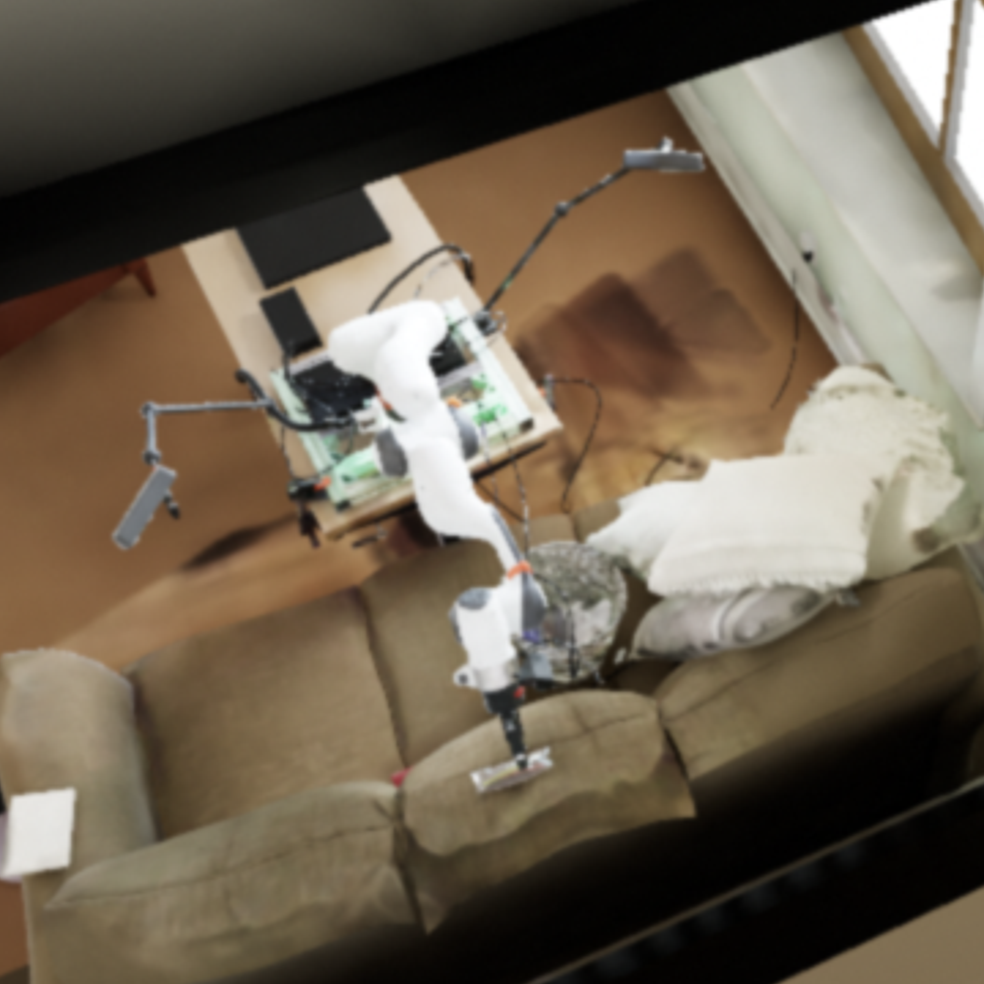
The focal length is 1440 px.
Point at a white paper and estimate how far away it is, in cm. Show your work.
Location: (31, 815)
Edges: (5, 830), (70, 836)
Apparent size = sqrt((70 - 5)^2 + (836 - 830)^2) = 65 px
Real size: about 13.4 cm
Distance from the camera = focal length * real size / apparent size = 1440 * 13.4 / 65 = 296.9 cm
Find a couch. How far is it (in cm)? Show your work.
Location: (255, 903)
Edges: (210, 825), (248, 970)
Apparent size = sqrt((248 - 210)^2 + (970 - 825)^2) = 150 px
Real size: about 29.9 cm
Distance from the camera = focal length * real size / apparent size = 1440 * 29.9 / 150 = 287.0 cm
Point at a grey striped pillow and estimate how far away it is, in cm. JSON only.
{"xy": [717, 621], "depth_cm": 297.2}
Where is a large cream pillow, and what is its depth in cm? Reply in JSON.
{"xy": [728, 531], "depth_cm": 298.4}
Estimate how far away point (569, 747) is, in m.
2.81
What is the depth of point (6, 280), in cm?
119.2
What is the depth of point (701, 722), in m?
2.84
